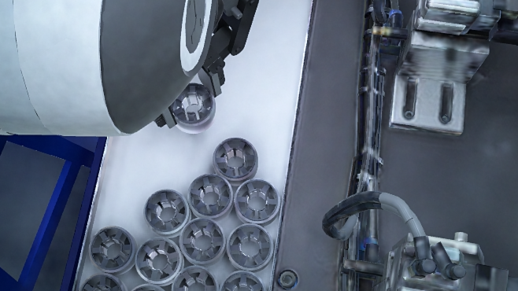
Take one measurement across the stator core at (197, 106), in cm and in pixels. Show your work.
True span ≈ 3.8 cm
Edge pixels: (179, 129), (210, 92)
Apparent span = sqrt((210 - 179)^2 + (129 - 92)^2) = 48 px
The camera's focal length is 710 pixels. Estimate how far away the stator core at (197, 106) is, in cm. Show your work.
Depth = focal length * true span / apparent span = 710 * 3.8 / 48 = 56.2 cm
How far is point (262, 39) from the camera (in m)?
0.614
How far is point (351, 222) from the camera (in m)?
0.510
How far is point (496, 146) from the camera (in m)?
0.556
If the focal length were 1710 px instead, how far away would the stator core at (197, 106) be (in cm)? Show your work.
Depth = focal length * true span / apparent span = 1710 * 3.8 / 48 = 135.4 cm
